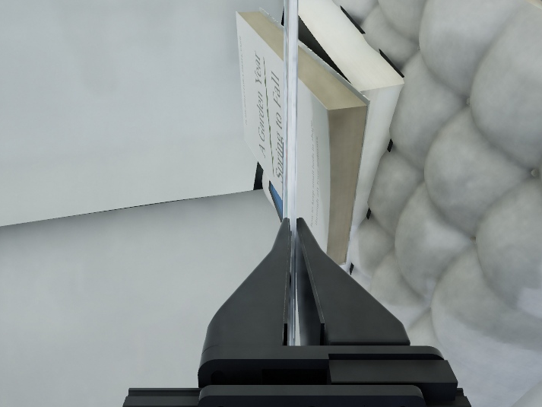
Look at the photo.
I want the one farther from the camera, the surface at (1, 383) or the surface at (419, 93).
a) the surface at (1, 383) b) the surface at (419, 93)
a

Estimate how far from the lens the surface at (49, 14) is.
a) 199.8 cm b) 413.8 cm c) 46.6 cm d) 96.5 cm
c

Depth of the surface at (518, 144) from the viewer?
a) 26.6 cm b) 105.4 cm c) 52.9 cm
a

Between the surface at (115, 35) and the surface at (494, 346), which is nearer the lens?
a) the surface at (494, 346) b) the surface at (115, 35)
a

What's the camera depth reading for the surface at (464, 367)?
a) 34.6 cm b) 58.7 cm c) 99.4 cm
a

